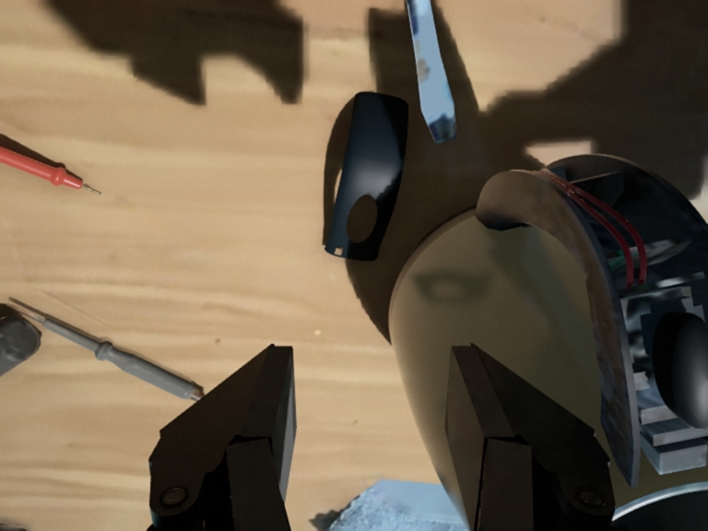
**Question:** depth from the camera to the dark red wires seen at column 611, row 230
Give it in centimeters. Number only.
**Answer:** 14.0

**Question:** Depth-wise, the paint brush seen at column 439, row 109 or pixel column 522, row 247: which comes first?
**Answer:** pixel column 522, row 247

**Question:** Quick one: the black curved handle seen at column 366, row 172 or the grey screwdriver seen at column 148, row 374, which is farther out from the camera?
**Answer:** grey screwdriver

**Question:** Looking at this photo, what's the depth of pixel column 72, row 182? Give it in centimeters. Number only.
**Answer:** 29.9

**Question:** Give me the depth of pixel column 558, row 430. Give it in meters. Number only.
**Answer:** 0.103

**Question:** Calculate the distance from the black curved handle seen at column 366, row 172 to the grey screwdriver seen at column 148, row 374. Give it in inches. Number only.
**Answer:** 8.0

